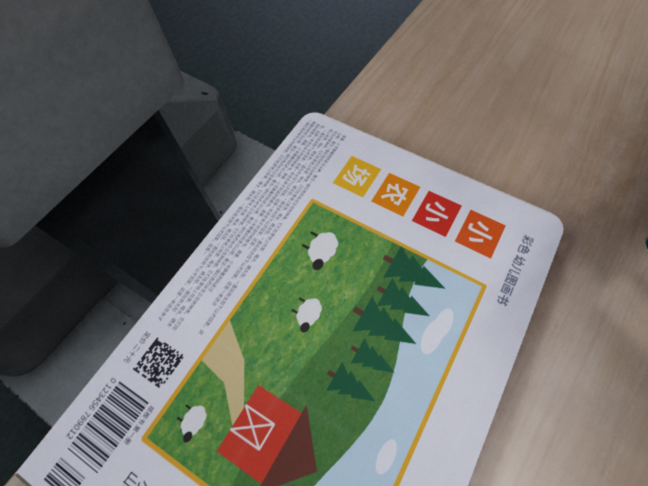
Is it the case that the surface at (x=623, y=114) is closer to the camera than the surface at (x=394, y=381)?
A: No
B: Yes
A
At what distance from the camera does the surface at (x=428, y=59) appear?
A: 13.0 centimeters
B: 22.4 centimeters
B
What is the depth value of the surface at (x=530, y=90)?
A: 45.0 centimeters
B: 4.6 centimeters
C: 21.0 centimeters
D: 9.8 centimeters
C
